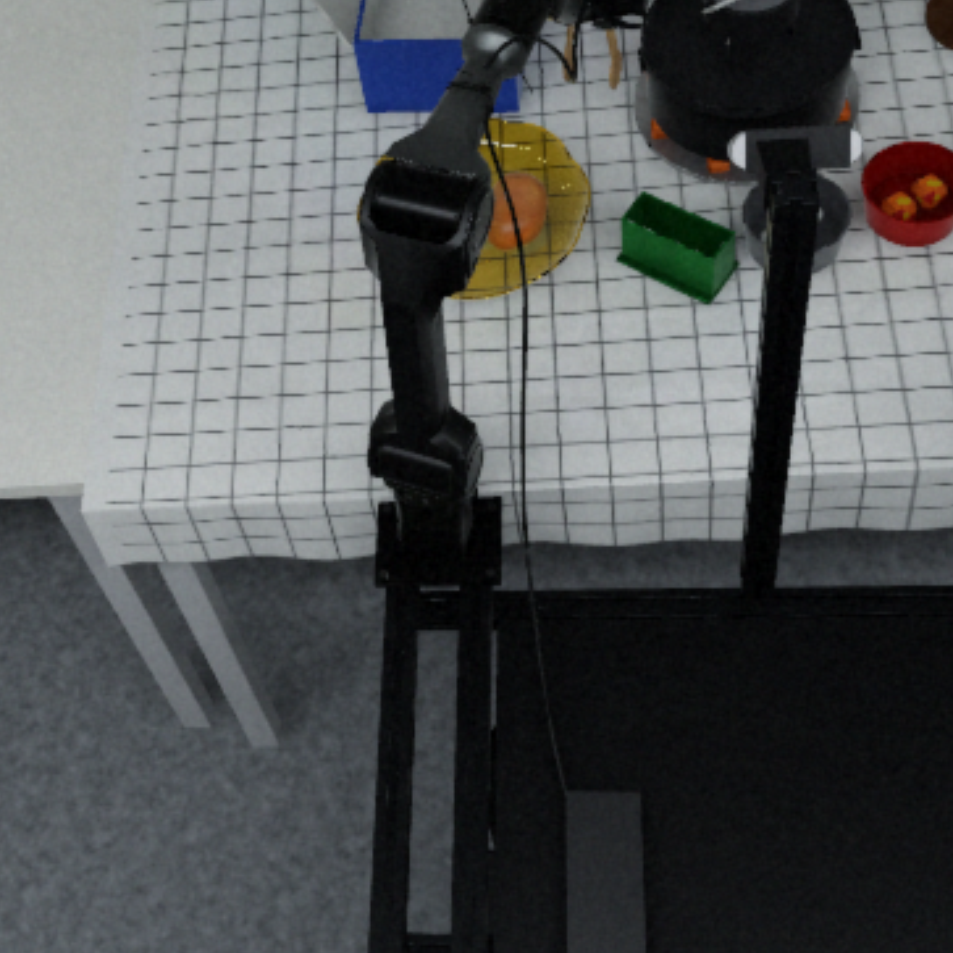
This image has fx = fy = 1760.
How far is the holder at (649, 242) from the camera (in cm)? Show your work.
True size ≈ 13.1 cm
Edge pixels: (619, 218), (732, 274)
Apparent size = √((732 − 619)² + (274 − 218)²) = 126 px
Depth = focal length × true size / apparent size = 1760 × 13.1 / 126 = 183.0 cm
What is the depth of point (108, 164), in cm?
207.7
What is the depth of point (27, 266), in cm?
201.8
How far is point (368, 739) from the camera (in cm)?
243.5
